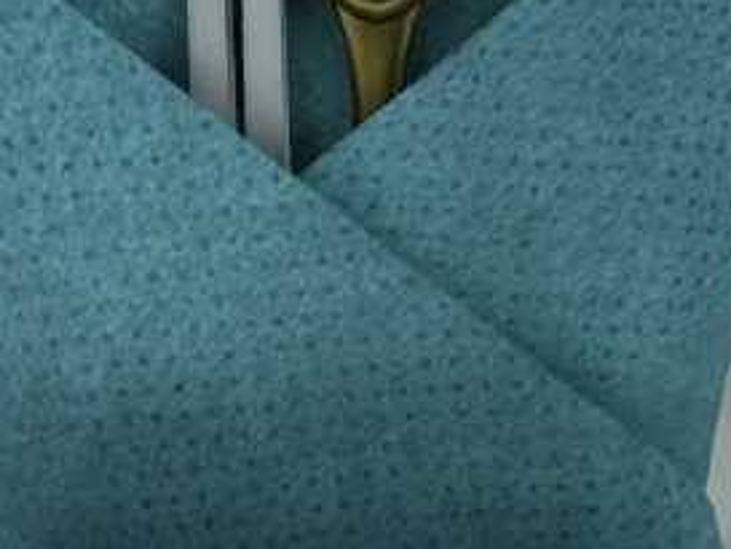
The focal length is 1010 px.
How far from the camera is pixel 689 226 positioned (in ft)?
0.27

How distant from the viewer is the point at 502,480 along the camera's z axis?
79mm

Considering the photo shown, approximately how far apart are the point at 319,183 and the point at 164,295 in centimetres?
1.6

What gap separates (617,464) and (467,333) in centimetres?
1.6

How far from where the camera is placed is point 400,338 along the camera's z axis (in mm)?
78

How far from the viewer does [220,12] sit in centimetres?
9.5

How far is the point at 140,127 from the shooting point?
7.6cm

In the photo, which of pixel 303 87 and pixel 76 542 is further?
pixel 303 87

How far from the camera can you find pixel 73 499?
0.08 meters

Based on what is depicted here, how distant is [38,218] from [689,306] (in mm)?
51

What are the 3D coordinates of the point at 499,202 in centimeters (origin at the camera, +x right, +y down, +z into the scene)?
(1.1, -0.6, 8.2)

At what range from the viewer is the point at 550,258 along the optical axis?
0.08 m

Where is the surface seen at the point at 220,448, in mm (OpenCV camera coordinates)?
(-11, 13, 77)

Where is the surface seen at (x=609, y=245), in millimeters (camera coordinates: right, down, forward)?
(19, -2, 81)

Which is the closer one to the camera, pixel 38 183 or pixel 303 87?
pixel 38 183

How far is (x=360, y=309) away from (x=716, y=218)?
0.03 m

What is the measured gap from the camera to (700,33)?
0.264 feet

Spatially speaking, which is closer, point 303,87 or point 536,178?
point 536,178

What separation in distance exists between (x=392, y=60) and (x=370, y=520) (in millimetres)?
43

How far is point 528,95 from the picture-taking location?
0.08 m
